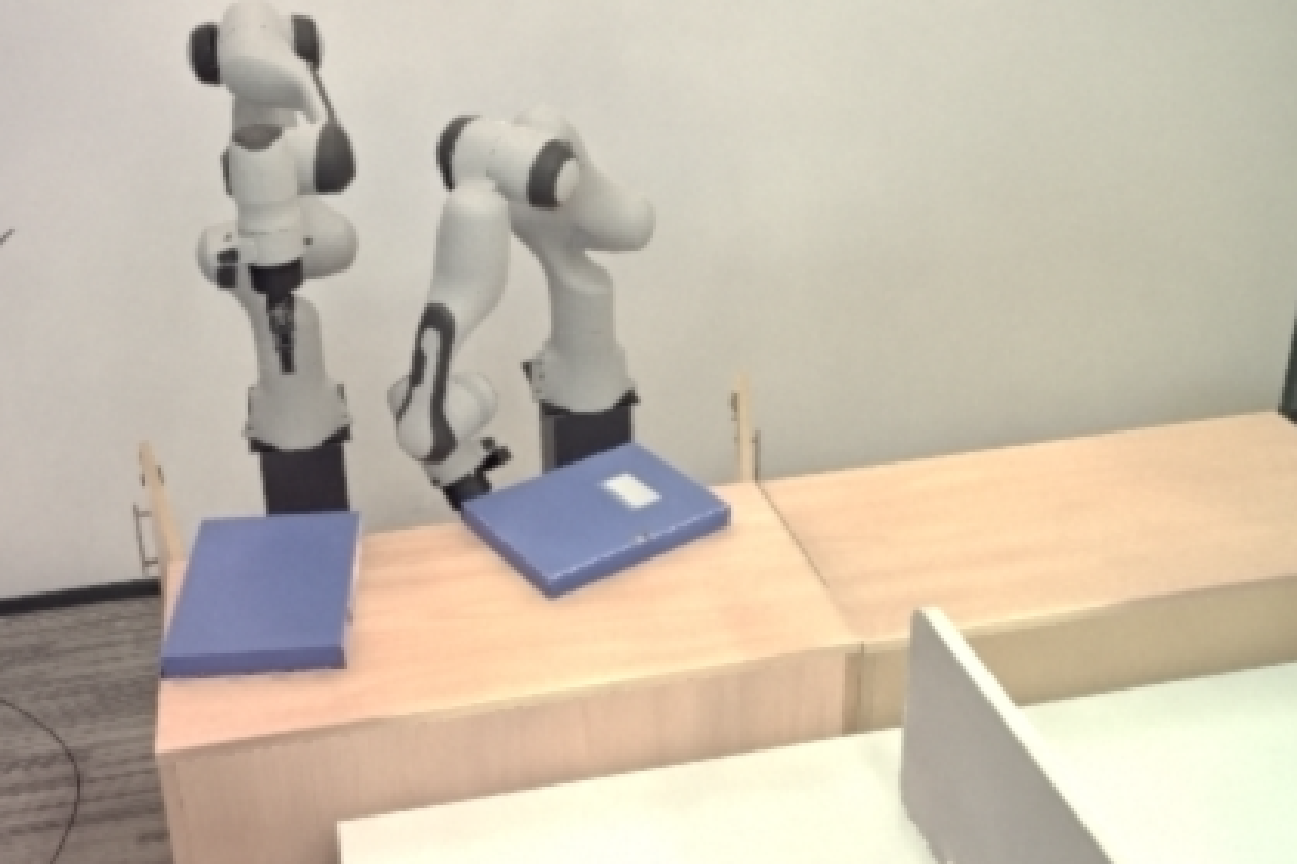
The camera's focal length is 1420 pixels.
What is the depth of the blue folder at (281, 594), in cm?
192.3
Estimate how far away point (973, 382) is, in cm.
373.1
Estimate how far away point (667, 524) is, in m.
2.031
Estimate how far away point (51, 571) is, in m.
3.430
